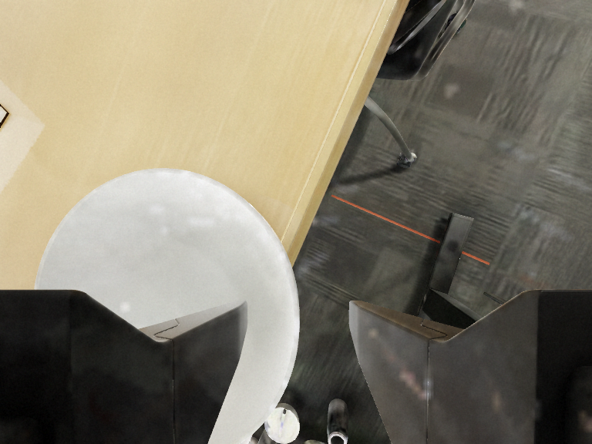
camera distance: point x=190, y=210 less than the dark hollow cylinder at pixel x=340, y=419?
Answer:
Yes.
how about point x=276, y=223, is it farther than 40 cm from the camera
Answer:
No.
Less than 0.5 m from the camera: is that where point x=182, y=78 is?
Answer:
Yes.
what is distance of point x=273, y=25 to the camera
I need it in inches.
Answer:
8.1 in.
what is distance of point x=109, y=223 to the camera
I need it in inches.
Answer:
7.1 in.
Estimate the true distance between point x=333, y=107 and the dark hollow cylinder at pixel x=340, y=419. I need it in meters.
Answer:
1.050 m.
